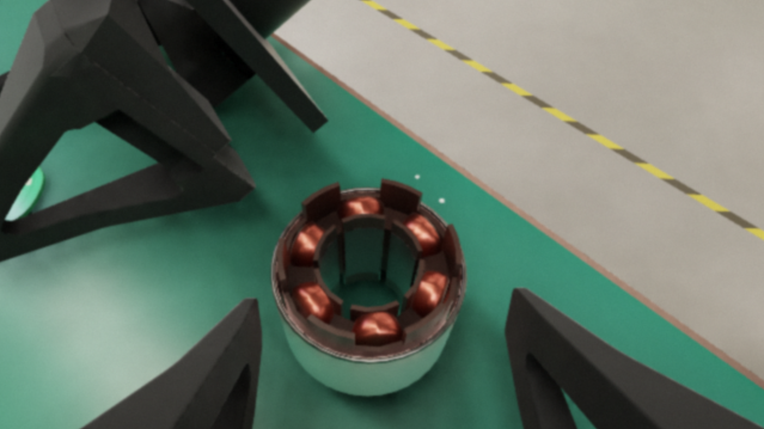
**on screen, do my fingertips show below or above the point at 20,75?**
In the image, the fingertips are below the point at 20,75.

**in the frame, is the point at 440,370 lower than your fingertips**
Yes.

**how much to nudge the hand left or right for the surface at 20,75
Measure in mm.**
Maybe 78 mm left.

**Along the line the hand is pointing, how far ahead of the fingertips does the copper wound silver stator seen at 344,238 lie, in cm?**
About 1.5 cm.

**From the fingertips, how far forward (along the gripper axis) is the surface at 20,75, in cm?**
1.8 cm.

